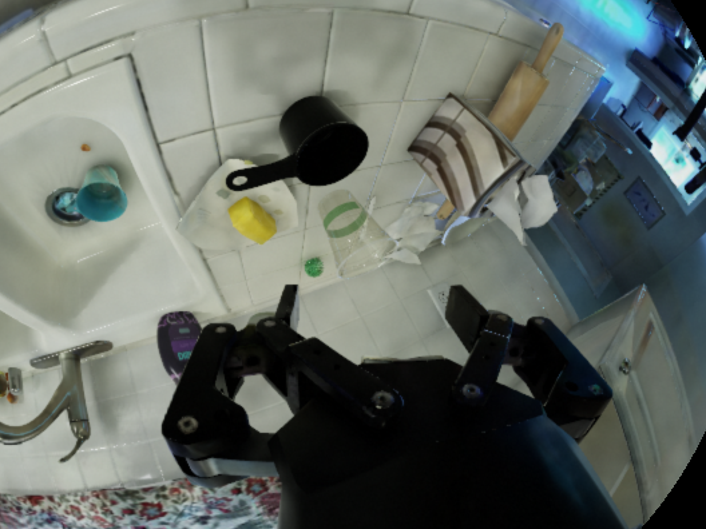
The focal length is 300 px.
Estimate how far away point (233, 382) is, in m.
0.107
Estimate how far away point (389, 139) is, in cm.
37.6
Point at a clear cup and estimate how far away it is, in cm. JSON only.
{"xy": [359, 229], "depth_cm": 37.4}
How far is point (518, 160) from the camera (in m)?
0.282
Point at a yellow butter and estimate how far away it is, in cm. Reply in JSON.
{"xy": [253, 226], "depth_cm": 35.6}
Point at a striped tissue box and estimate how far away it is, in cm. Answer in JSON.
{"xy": [488, 155], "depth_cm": 30.2}
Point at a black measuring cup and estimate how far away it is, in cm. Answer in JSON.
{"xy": [336, 152], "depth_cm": 31.2}
